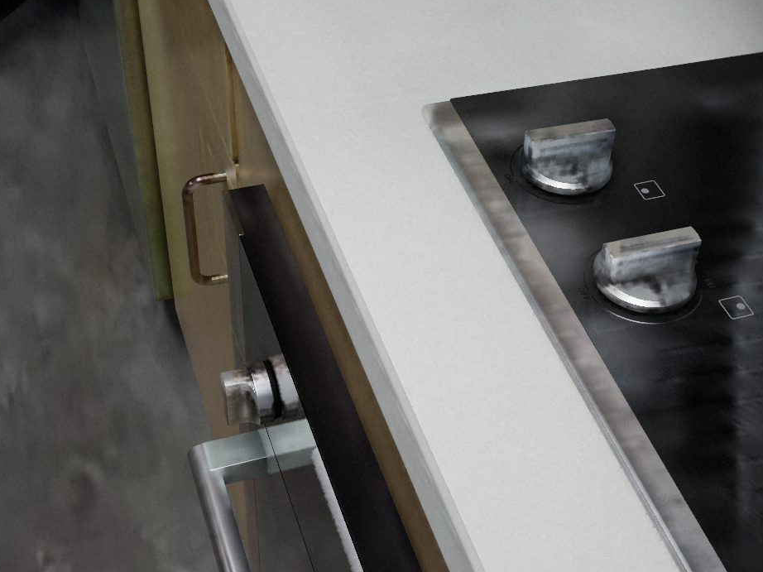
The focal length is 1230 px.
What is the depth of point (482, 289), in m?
0.502
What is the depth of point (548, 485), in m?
0.433
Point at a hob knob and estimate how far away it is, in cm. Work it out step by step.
Location: (576, 164)
Endpoints: (519, 167), (610, 154)
Span in the image = sqrt((610 - 519)^2 + (167 - 154)^2) = 92 px
Physical span: about 4.1 cm
Depth = focal length * physical span / span in the image = 1230 * 4.1 / 92 = 54.8 cm
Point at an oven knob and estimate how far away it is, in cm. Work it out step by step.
Location: (247, 399)
Endpoints: (222, 398), (276, 389)
Span in the image = sqrt((276 - 222)^2 + (398 - 389)^2) = 55 px
Physical span: about 3.2 cm
Depth = focal length * physical span / span in the image = 1230 * 3.2 / 55 = 71.6 cm
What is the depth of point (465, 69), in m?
0.615
